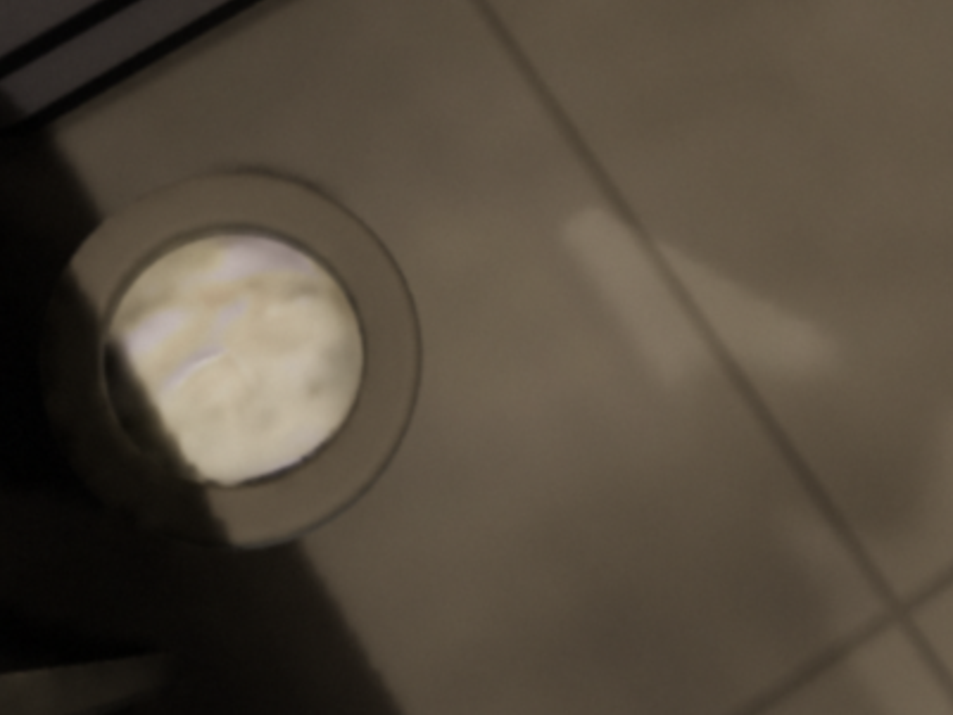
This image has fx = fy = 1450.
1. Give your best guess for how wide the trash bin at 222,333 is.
Approx. 0.19 m.
